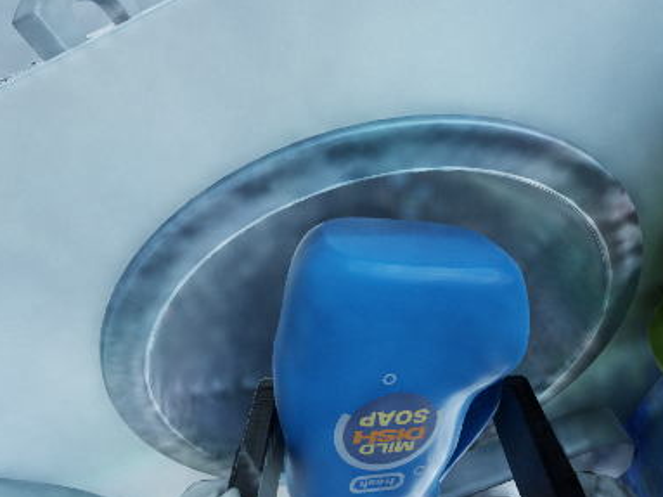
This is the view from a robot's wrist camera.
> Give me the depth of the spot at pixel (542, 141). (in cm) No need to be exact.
Estimated at 8 cm.
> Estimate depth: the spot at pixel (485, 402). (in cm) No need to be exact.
Close to 12 cm.
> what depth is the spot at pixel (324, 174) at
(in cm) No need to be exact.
That's 8 cm.
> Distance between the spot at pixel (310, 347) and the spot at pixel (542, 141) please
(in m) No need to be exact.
Best guess: 0.07 m.
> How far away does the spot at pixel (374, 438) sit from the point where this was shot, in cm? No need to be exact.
It's about 10 cm away.
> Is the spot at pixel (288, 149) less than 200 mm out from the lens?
yes
